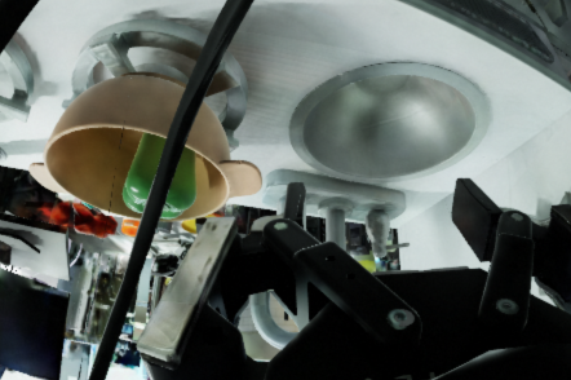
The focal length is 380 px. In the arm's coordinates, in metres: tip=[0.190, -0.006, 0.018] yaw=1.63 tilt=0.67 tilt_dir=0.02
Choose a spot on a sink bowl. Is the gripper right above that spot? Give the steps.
Sink bowl: pixel (345, 122)
Going straight down, the gripper lands at: (362, 42)
Error right in the picture ≈ -0.002 m
Error up in the picture ≈ -0.140 m
Picture right, in the arm's axes = (cos(yaw), sin(yaw)) = (cos(1.63), sin(1.63)) = (-0.059, 0.998)
Picture up, in the arm's axes = (-sin(yaw), cos(yaw)) = (-0.998, -0.059)
Move = error right × picture right + error up × picture up = -0.002 × (-0.059, 0.998) + (-0.140) × (-0.998, -0.059) = (0.140, 0.006) m
Goal = tip + move = (0.190, -0.006) + (0.140, 0.006) = (0.330, 0.000) m
Distance to move = √(0.140² + 0.006²) = 0.140 m
Lined up (within 0.02 m)? 0.140 ≥ 0.02, so no
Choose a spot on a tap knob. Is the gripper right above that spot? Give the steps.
Tap knob: pixel (377, 228)
Going straight down, the gripper lands at: (362, 42)
Error right in the picture ≈ 0.032 m
Error up in the picture ≈ -0.213 m
Picture right, in the arm's axes = (cos(yaw), sin(yaw)) = (cos(1.63), sin(1.63)) = (-0.059, 0.998)
Picture up, in the arm's axes = (-sin(yaw), cos(yaw)) = (-0.998, -0.059)
Move = error right × picture right + error up × picture up = 0.032 × (-0.059, 0.998) + (-0.213) × (-0.998, -0.059) = (0.211, 0.045) m
Goal = tip + move = (0.190, -0.006) + (0.211, 0.045) = (0.401, 0.039) m
Distance to move = √(0.211² + 0.045²) = 0.216 m
Lined up (within 0.02 m)? 0.216 ≥ 0.02, so no
